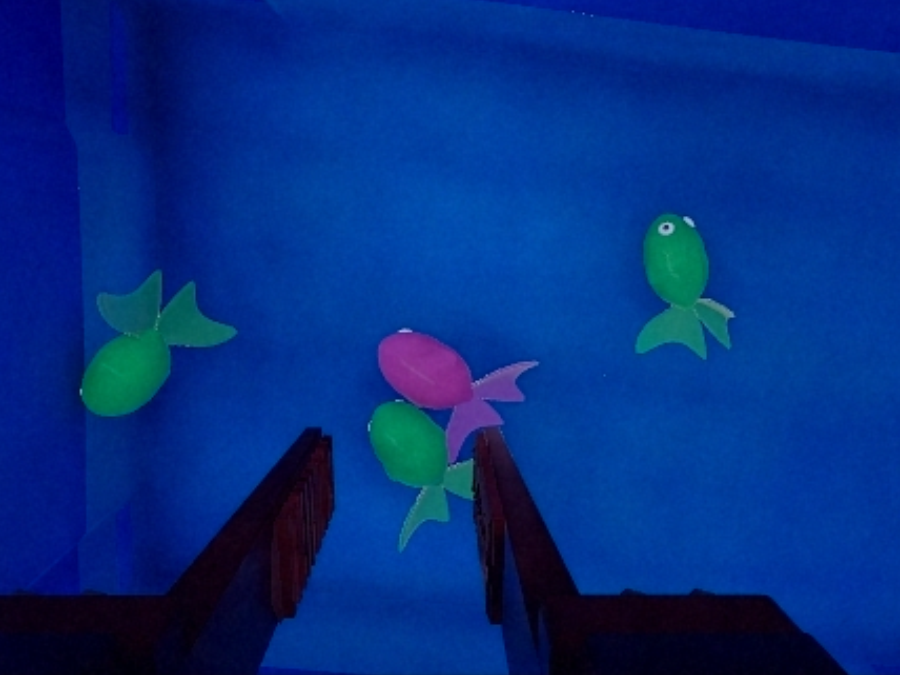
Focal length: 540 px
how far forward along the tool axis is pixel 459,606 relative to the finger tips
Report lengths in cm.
2.9cm
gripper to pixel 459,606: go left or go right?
right
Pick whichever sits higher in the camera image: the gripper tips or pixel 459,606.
the gripper tips
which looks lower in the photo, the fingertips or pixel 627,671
pixel 627,671
